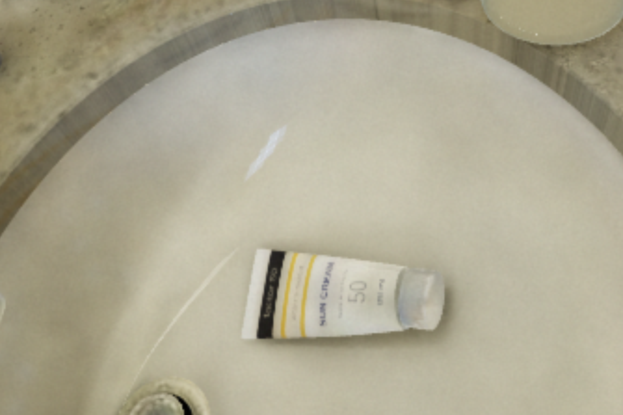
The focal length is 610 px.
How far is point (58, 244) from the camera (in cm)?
36.0
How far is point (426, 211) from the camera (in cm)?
40.4
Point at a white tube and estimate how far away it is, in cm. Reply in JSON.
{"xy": [369, 306], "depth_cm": 35.6}
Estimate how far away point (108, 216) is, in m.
0.387
